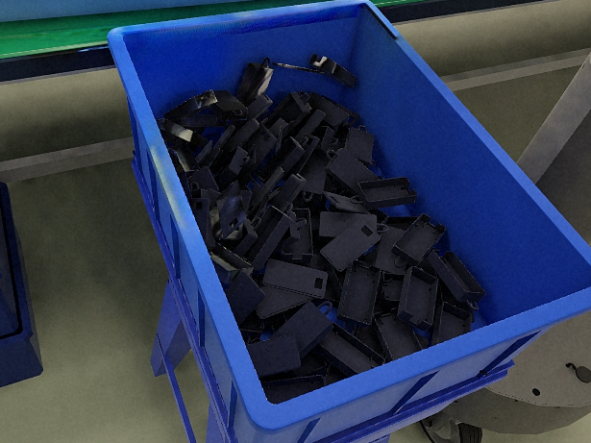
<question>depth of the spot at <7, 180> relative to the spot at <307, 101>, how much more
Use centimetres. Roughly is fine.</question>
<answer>approximately 50 cm</answer>
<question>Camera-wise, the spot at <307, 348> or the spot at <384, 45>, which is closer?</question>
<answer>the spot at <307, 348></answer>
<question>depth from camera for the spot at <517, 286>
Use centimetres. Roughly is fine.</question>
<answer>approximately 58 cm</answer>
